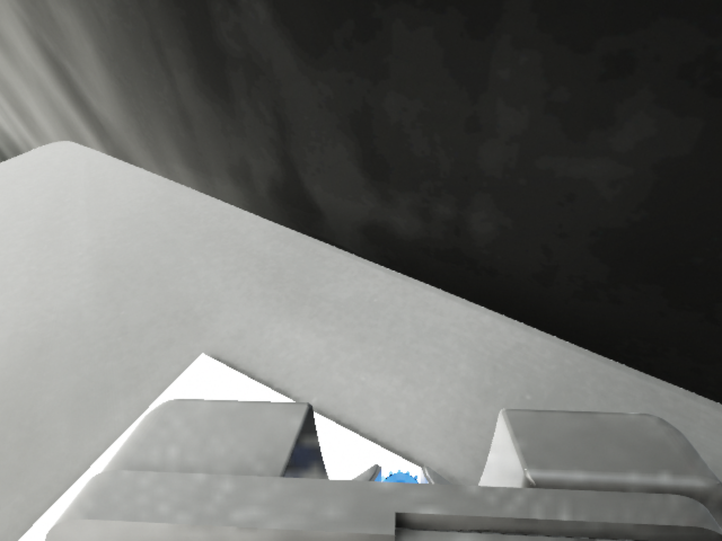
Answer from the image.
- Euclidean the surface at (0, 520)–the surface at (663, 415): 365 millimeters
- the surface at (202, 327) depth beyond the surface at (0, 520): 83 millimeters
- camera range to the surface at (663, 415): 239 millimeters
